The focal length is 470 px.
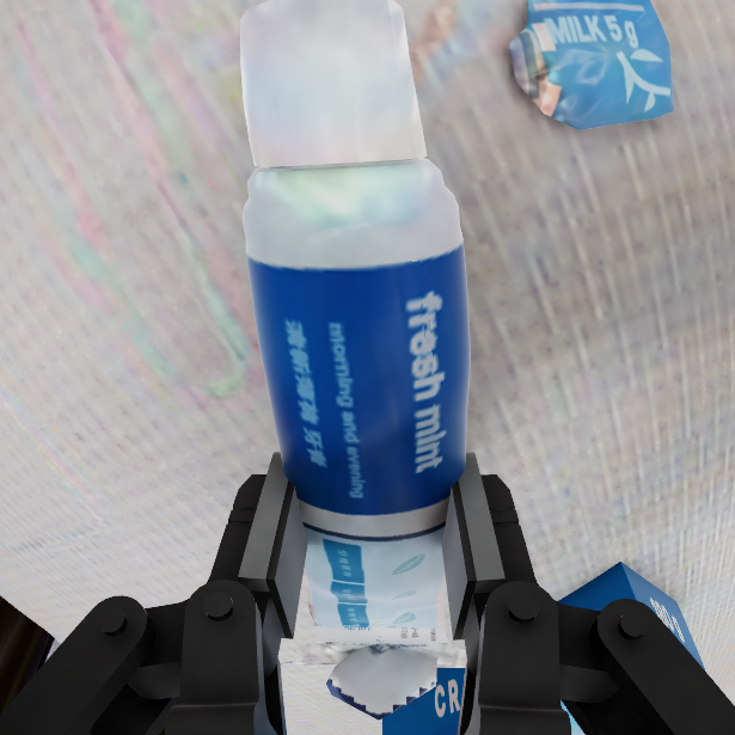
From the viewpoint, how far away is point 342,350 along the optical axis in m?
0.065

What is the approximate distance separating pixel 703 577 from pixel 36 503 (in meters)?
0.403

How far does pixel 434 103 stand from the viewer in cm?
11.3

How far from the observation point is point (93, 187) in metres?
0.124

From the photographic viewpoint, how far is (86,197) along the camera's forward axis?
125mm

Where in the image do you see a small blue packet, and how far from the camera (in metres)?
(619, 81), 0.097 metres

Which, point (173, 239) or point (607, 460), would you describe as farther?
point (607, 460)

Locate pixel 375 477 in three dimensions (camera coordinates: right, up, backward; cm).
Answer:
(0.1, -2.0, -8.2)

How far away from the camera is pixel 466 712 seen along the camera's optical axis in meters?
0.065

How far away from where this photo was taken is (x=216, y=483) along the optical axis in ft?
0.602

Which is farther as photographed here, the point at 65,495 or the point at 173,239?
the point at 65,495

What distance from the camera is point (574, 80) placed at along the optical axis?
9.9 centimetres

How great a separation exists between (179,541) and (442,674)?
19.1cm

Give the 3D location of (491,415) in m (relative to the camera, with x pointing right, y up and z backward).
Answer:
(0.045, -0.017, -0.163)

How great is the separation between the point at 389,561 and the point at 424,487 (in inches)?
1.12

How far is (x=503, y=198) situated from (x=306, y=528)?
0.340 ft

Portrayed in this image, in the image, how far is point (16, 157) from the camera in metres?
0.116

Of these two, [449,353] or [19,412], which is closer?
[449,353]
